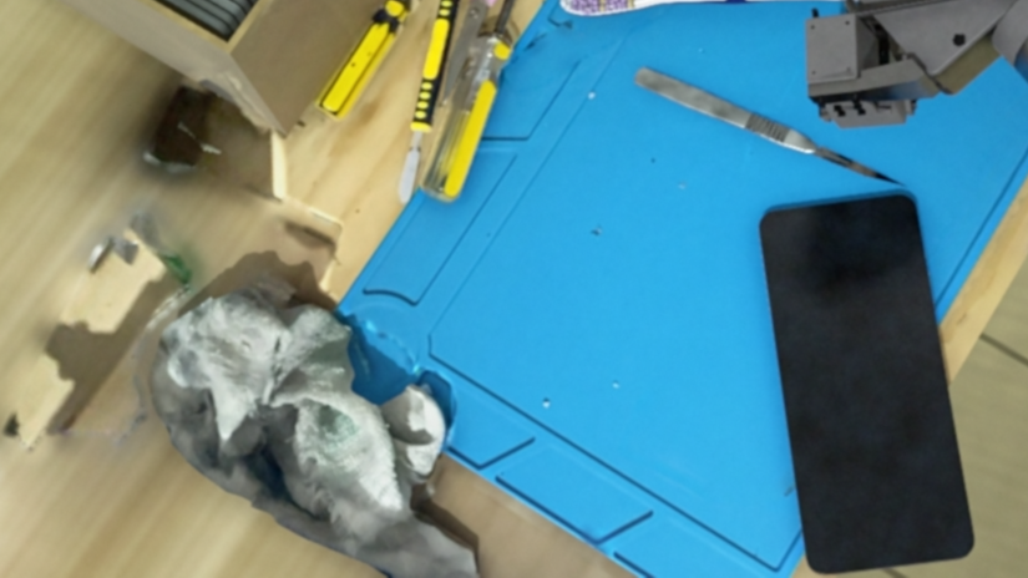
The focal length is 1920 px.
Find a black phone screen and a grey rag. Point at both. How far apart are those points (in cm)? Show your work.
Black phone screen: pixel (877, 320), depth ≈ 84.7 cm
Grey rag: pixel (278, 417), depth ≈ 84.4 cm
Difference across the image ≈ 26.7 cm
Depth difference = 84.7 - 84.4 = 0.3 cm
Distance = √(difference across the image² + depth difference²) = √(26.7² + 0.3²) = 26.7 cm
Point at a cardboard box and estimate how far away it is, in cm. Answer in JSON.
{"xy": [299, 23], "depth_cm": 86.0}
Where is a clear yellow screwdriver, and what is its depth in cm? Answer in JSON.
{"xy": [445, 182], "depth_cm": 87.2}
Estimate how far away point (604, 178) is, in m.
0.888
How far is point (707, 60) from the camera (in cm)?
90.4
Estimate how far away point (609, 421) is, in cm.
84.7
